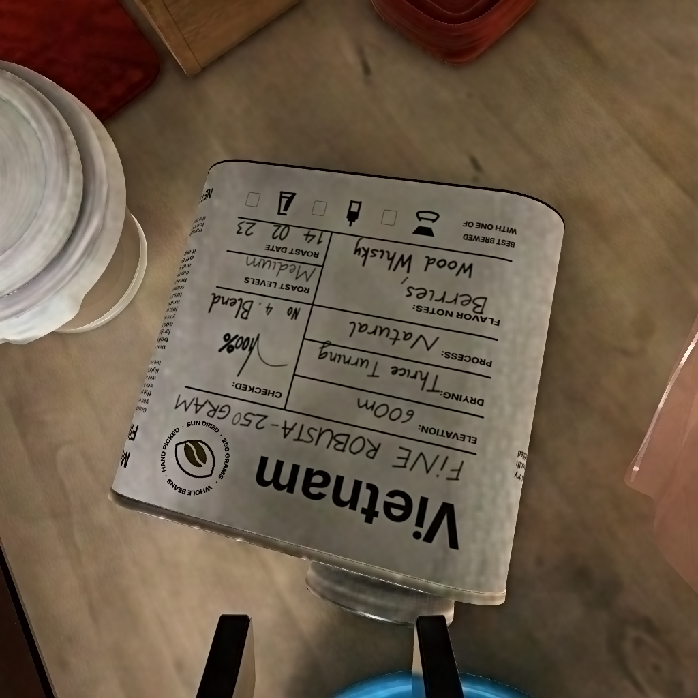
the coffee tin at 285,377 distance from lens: 14.8 cm
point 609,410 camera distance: 18.8 cm
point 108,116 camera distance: 25.4 cm
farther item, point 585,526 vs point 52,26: point 52,26
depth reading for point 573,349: 19.5 cm
